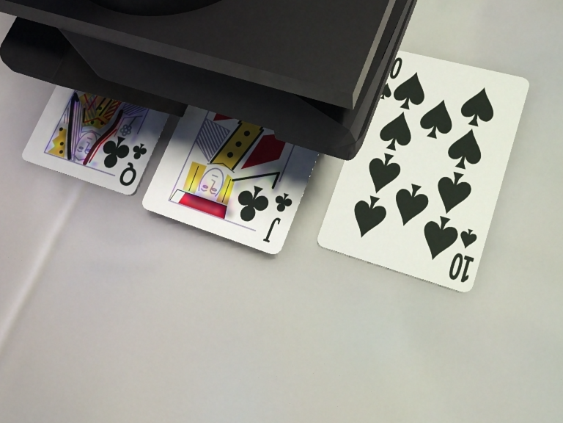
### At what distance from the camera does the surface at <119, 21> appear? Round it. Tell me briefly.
Close to 11 cm.

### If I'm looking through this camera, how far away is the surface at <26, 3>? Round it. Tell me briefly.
Looks like 11 cm.

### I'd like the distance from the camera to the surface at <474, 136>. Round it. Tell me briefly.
Roughly 21 cm from the viewpoint.

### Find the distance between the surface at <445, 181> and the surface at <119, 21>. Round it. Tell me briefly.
About 14 cm.

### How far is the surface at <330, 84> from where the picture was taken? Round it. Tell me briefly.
About 10 cm.

